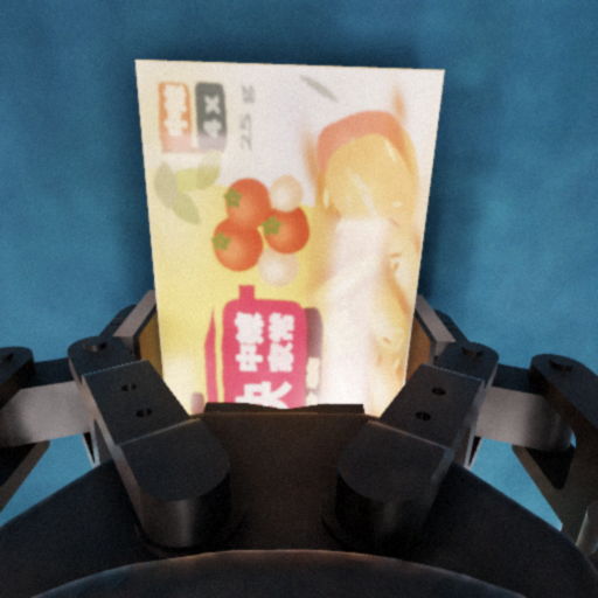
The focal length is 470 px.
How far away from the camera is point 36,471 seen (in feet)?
0.591

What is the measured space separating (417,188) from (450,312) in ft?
0.180

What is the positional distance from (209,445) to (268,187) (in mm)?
74

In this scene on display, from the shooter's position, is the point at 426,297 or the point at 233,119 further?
the point at 426,297

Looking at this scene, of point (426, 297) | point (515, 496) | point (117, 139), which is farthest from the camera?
point (515, 496)

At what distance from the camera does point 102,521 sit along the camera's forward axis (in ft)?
0.207

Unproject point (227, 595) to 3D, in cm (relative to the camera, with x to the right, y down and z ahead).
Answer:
(-0.4, 1.7, 2.6)

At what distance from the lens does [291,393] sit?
14.2cm

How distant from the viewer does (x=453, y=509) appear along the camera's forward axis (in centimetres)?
6.7

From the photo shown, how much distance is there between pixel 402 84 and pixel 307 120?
0.079 ft

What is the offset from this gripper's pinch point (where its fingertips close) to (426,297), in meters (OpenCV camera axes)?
(0.047, -0.007, 0.001)

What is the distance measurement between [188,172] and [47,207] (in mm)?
56

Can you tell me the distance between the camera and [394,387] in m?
0.143

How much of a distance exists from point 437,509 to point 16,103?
148mm

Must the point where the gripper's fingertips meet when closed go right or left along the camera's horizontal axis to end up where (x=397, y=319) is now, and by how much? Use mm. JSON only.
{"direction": "right", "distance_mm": 33}

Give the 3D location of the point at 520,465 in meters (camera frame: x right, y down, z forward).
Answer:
(0.087, 0.066, 0.184)

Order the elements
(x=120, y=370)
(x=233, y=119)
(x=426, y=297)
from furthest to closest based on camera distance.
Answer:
1. (x=426, y=297)
2. (x=233, y=119)
3. (x=120, y=370)

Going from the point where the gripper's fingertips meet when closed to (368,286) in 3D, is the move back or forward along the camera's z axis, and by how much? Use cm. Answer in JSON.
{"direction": "back", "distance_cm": 2.6}

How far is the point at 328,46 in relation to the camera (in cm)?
13.0

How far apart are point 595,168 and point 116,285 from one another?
156mm

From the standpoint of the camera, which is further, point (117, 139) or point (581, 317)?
point (581, 317)

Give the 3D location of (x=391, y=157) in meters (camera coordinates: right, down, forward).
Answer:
(0.024, -0.036, 0.118)

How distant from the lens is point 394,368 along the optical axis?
0.460ft

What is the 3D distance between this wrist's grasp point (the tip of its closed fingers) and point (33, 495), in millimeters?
127

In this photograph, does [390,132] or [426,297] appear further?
[426,297]

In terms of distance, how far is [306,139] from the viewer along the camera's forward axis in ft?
0.381

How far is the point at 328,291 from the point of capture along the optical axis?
13.1 cm
